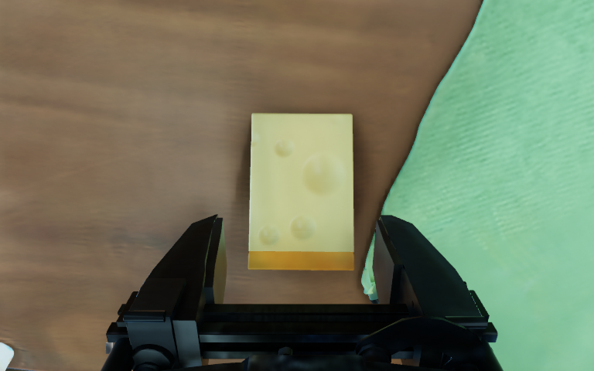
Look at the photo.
Along the gripper's pointing direction, the surface at (142, 278) lies ahead of the fingertips by one inch.
Of the two candidates, the surface at (113, 226) and the surface at (554, 35), the one nearest the TCP is the surface at (113, 226).
In the left-right direction, the surface at (142, 278) is displaced from the claw by three inches to the left.
Per the wrist feed, pointing the jaws at the surface at (142, 278) needs a move down.
